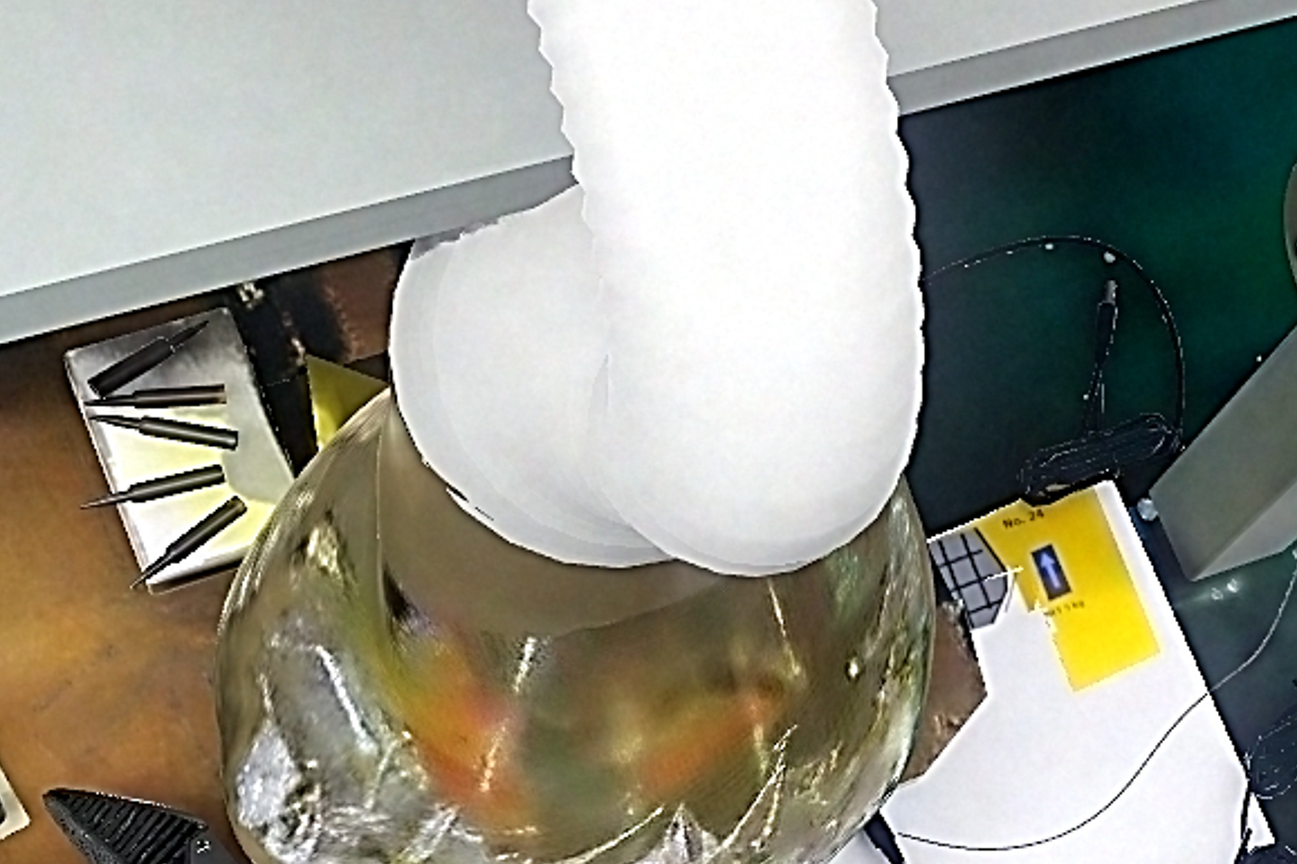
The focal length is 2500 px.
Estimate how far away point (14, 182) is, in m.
0.470
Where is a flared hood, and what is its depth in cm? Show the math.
Pixel: (759, 737)
Edge pixels: (224, 604), (910, 762)
Span in pixels = sqrt((910 - 224)^2 + (762 - 604)^2) = 704 px
Real span: about 18.4 cm
Depth = focal length * real span / span in pixels = 2500 * 18.4 / 704 = 65.3 cm
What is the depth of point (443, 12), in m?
0.504
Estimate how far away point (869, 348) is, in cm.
44.1
